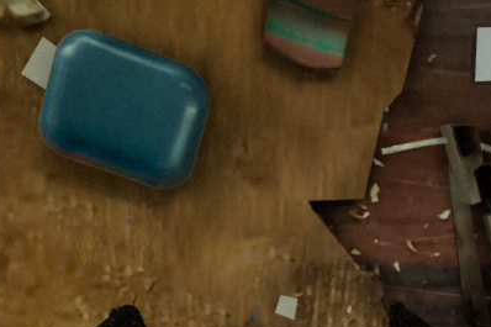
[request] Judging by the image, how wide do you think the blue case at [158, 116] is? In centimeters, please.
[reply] 5 cm.
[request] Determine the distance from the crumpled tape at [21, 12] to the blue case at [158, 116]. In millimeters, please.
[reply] 64 mm.
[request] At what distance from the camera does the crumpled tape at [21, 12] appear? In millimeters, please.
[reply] 129 mm.
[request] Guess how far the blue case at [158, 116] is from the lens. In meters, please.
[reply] 0.12 m.
